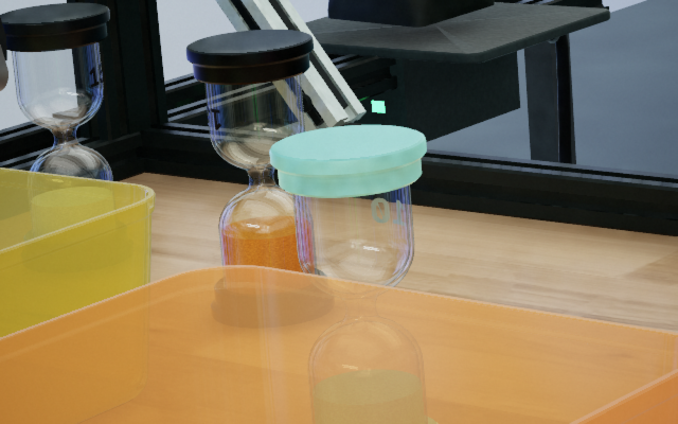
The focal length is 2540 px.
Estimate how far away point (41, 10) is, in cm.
102.1
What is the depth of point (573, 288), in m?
0.939
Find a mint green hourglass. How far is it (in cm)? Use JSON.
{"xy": [328, 166], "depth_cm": 72.5}
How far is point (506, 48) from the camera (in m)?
1.283
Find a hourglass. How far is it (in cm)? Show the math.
Pixel: (49, 70)
Endpoints: (16, 93), (103, 91)
Span in the image = √((103 - 16)² + (93 - 91)²) = 87 px
Real span ≈ 3.5 cm
Depth = focal length × real span / span in the image = 2540 × 3.5 / 87 = 102.2 cm
